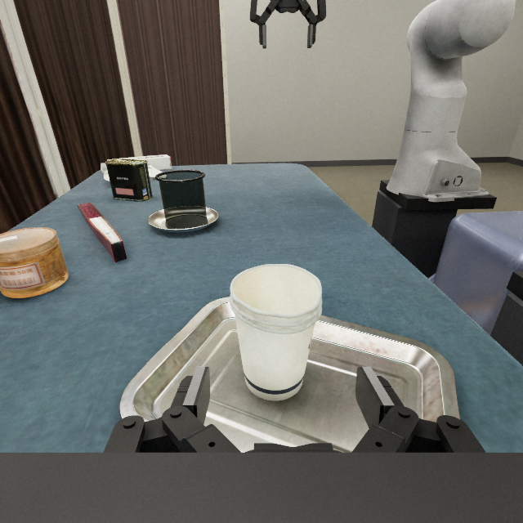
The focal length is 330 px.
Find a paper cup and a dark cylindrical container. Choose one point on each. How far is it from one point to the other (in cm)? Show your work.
Paper cup: pixel (273, 302), depth ≈ 30.4 cm
Dark cylindrical container: pixel (182, 185), depth ≈ 58.4 cm
Difference in the image plane ≈ 23.2 cm
Depth difference = 58.4 − 30.4 = 28.0 cm
Total distance = √(difference in the image plane² + depth difference²) = √(23.2² + 28.0²) = 36.4 cm
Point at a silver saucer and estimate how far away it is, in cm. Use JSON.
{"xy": [154, 220], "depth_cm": 66.5}
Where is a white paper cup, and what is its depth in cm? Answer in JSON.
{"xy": [282, 373], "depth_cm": 26.2}
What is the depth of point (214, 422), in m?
0.265
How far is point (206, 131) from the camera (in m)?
1.695
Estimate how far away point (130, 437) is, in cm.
13.1
